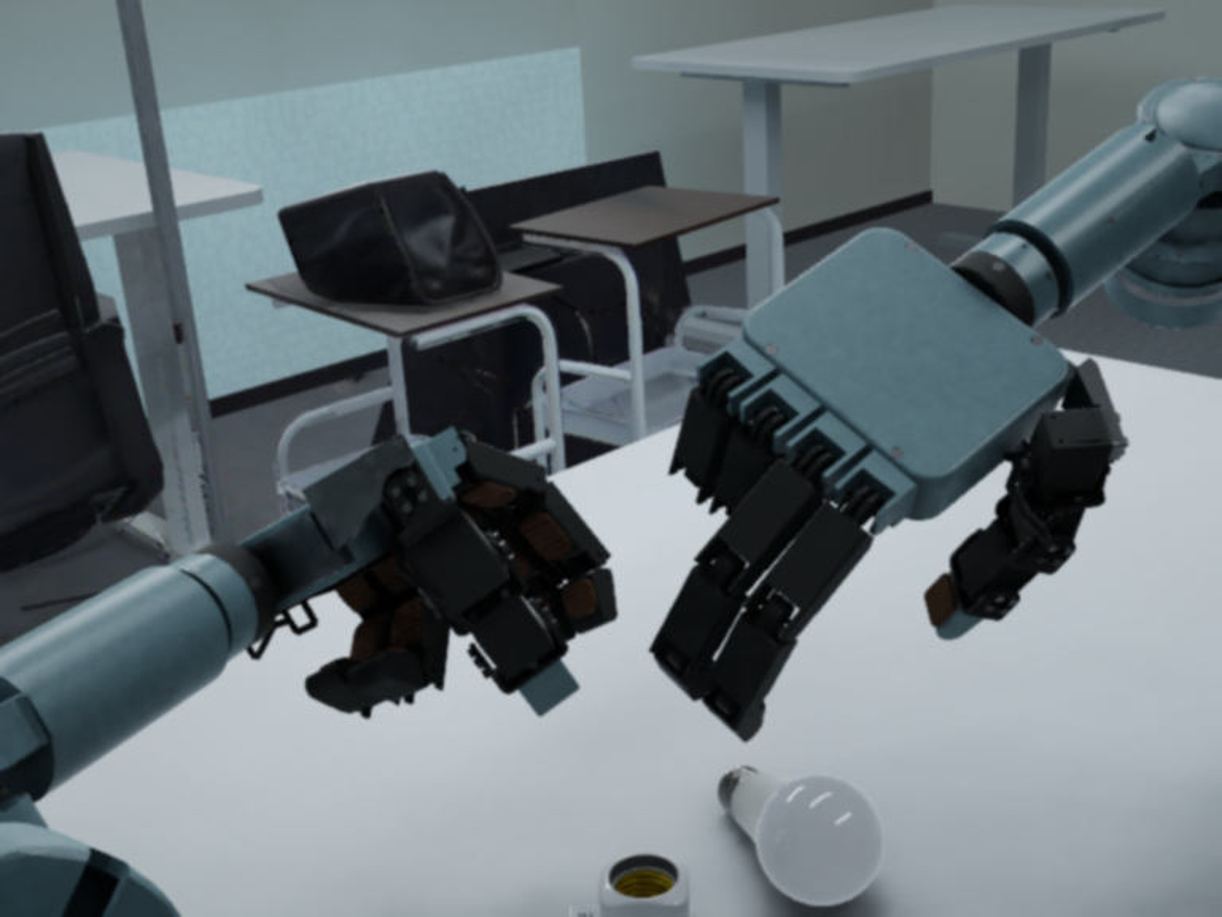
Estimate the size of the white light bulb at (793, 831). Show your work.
Real size: about 5.8 cm
Opposite edges: (757, 856), (859, 789)
Size in pixels = sqrt((859 - 757)^2 + (856 - 789)^2) = 122 px
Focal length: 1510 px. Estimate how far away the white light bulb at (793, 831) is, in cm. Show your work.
Depth = focal length * real size / size in pixels = 1510 * 5.8 / 122 = 71.8 cm
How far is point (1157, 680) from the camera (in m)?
0.905
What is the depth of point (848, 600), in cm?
102.5
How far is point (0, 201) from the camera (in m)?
1.740
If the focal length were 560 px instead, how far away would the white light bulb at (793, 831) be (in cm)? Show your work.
Depth = focal length * real size / size in pixels = 560 * 5.8 / 122 = 26.6 cm
